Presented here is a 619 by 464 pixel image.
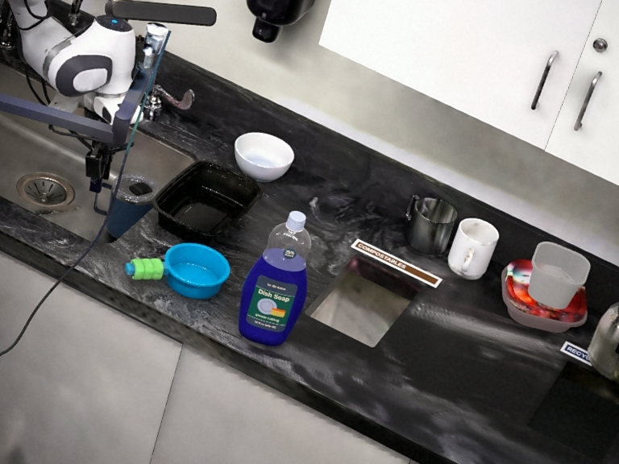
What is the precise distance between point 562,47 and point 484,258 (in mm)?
637

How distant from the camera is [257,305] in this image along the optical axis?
350.6 cm

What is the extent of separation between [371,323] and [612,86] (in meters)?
0.931

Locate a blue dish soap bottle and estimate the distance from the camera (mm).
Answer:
(271, 282), 3471 mm

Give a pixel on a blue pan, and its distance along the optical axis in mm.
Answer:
(196,272), 3666 mm

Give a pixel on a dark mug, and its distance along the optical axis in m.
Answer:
(434, 211), 3.940 m

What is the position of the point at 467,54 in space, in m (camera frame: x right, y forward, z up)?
(0.264, 3.396, 0.298)

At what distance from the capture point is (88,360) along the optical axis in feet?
12.128

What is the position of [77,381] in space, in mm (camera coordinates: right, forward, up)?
(-427, 3732, -275)

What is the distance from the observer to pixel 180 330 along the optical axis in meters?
3.556

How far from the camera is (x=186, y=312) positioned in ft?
11.725

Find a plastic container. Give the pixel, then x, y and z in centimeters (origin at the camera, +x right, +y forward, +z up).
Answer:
[526,310], at (40.2, 374.7, -14.5)

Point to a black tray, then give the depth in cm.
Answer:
(222, 191), 388.3 cm

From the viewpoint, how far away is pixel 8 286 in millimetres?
3698

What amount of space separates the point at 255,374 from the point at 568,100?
0.722 meters

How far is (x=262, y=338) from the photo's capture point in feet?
11.608

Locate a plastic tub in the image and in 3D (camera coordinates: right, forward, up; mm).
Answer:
(553,283), at (449, 3731, -94)

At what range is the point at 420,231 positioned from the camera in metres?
3.878

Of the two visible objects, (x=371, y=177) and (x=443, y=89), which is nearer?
(x=443, y=89)

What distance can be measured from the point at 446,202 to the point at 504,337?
12.63 inches

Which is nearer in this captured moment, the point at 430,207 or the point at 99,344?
the point at 99,344

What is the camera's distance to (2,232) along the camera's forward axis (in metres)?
3.630

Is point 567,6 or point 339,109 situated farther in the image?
point 339,109
